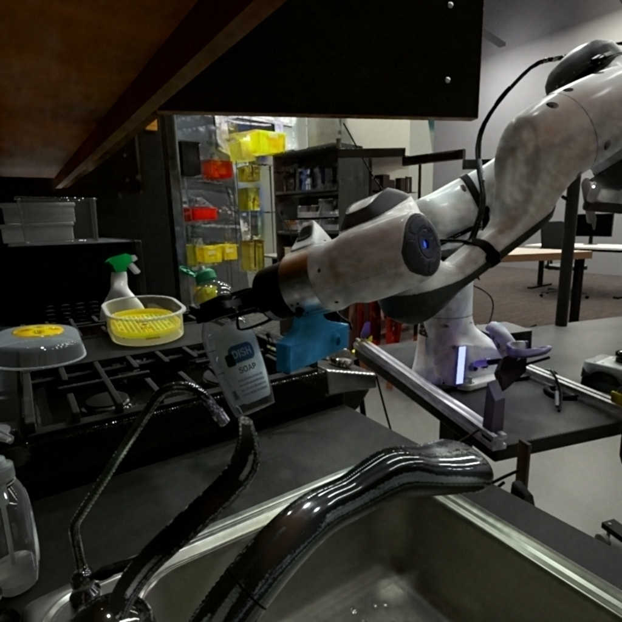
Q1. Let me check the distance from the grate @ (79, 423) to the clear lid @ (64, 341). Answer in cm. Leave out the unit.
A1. 29.5

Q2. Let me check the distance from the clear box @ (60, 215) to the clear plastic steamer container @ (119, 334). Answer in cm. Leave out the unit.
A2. 60.5

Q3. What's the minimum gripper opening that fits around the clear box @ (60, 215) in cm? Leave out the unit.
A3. 13.7

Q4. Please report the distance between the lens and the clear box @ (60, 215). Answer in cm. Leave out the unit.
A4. 134.3

